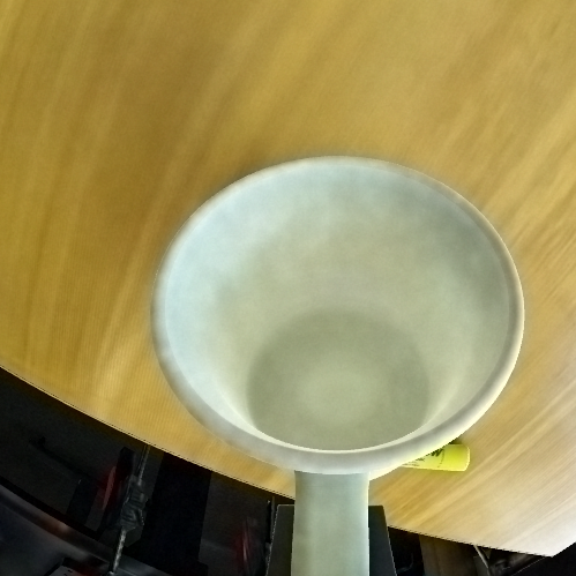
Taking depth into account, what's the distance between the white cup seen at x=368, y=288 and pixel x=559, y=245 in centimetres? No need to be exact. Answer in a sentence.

It comes to 11 centimetres.

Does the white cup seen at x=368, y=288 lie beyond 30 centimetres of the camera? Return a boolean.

false

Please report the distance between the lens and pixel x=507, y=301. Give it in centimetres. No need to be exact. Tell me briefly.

Around 10 centimetres.

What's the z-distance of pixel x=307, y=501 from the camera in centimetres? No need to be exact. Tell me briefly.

Approximately 8 centimetres.

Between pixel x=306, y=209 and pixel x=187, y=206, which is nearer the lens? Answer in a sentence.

It's pixel x=306, y=209.

